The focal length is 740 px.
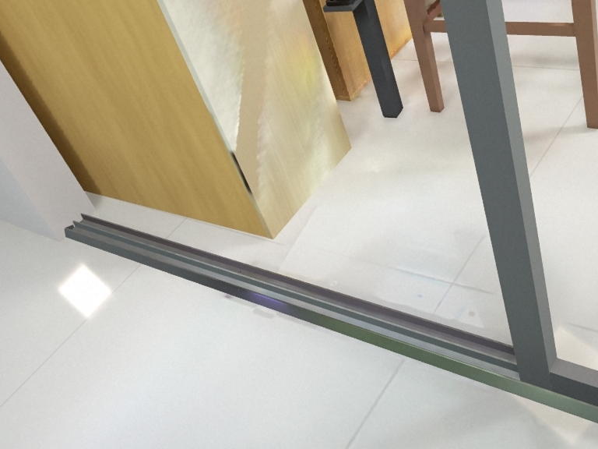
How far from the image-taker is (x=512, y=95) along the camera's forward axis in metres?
0.872

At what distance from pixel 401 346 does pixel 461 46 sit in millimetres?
688

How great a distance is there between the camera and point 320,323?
1499 mm

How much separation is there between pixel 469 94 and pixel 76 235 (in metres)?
1.408

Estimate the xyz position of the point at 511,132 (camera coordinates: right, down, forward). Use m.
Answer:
(0.255, -0.111, 0.889)

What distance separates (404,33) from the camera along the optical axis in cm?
225.1

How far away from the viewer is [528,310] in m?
1.093

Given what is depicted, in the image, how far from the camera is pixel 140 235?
192.5 cm

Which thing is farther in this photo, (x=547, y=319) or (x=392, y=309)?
(x=392, y=309)

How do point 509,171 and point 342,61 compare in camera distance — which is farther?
point 342,61

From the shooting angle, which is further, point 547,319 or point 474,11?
point 547,319

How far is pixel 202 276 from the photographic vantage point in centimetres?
170.7

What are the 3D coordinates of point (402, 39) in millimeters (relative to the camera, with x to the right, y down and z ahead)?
(316, -563, 2252)

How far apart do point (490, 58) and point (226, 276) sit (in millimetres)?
1004

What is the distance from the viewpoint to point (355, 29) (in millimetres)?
2064

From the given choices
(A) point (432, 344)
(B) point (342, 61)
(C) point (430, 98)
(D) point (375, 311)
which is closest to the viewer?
(A) point (432, 344)

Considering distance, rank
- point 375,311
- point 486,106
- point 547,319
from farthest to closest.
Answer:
point 375,311, point 547,319, point 486,106

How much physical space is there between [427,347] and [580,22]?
0.750 meters

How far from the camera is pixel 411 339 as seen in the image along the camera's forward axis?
1.395 metres

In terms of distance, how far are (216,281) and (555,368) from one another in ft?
2.577

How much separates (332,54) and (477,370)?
1065 millimetres

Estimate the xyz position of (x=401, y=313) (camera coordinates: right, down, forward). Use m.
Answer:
(0.198, 0.172, 1.428)

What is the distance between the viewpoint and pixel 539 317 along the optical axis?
1089 mm
